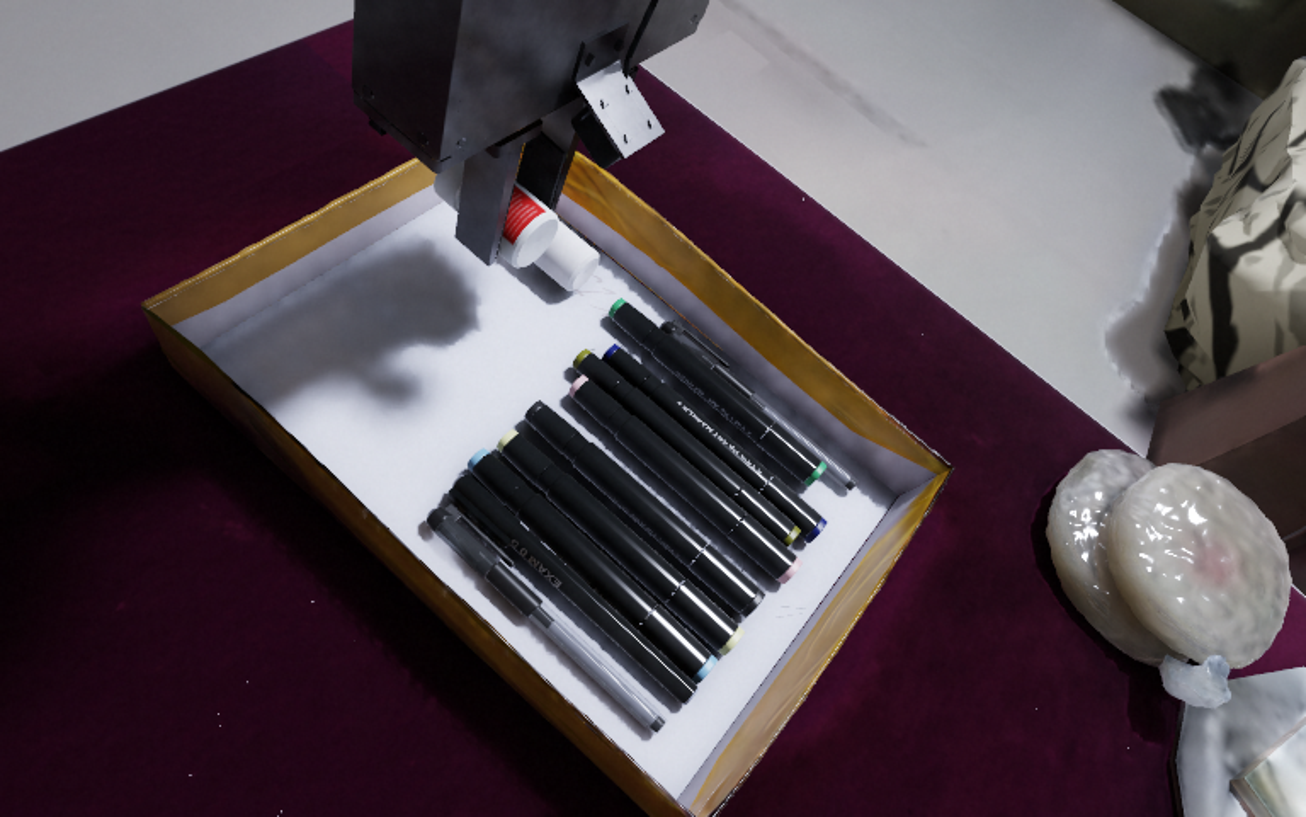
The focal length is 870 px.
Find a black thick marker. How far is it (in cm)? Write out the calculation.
Location: (613, 487)
Edge pixels: (569, 441), (756, 607)
Size in the image = sqrt((756 - 569)**2 + (607 - 441)**2) = 250 px
Physical size ~ 12.2 cm
Depth = focal length * physical size / size in the image = 870 * 12.2 / 250 = 42.5 cm
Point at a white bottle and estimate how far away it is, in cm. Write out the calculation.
Location: (516, 244)
Edge pixels: (521, 267), (537, 198)
Size in the image = sqrt((537 - 521)**2 + (267 - 198)**2) = 71 px
Physical size ~ 3.4 cm
Depth = focal length * physical size / size in the image = 870 * 3.4 / 71 = 41.7 cm
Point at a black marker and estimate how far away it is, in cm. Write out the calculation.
Location: (794, 513)
Edge pixels: (644, 380), (819, 533)
Size in the image = sqrt((819 - 644)**2 + (533 - 380)**2) = 232 px
Physical size ~ 12.2 cm
Depth = focal length * physical size / size in the image = 870 * 12.2 / 232 = 45.8 cm
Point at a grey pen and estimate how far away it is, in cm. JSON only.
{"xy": [832, 468], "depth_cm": 48.4}
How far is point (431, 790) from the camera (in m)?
0.350
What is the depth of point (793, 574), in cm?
43.5
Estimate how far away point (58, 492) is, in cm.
36.6
